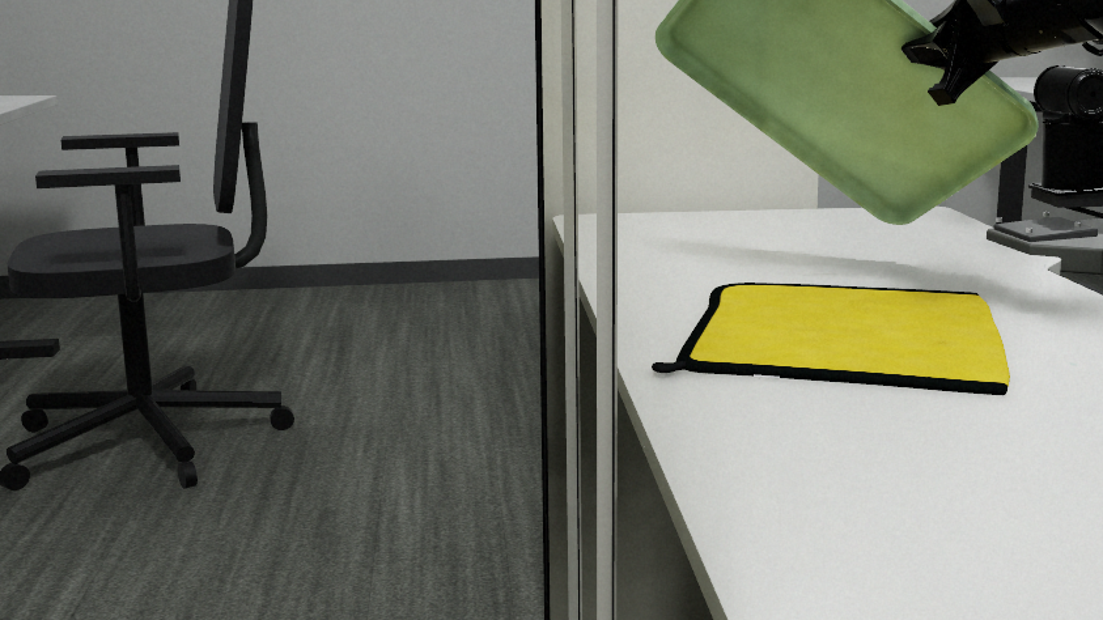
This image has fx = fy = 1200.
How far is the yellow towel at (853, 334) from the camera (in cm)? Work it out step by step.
Real size ≈ 28.1 cm
Opposite edges: (697, 324), (1003, 345)
Size in the image = √((1003 − 697)² + (345 − 324)²) = 307 px
Depth = focal length × real size ÷ size in the image = 1200 × 28.1 ÷ 307 = 109.8 cm
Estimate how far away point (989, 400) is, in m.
0.963
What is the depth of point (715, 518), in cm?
74.6
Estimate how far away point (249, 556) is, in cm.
229.6
